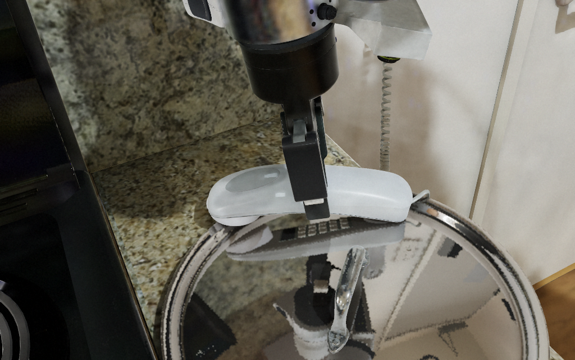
In this image, the depth of the coiled phone cord at (383, 167) is roughly 0.766 metres.
In this image, the depth of pixel (336, 313) is roughly 0.398 metres.
The photo places pixel (346, 319) at a depth of 0.415 metres.
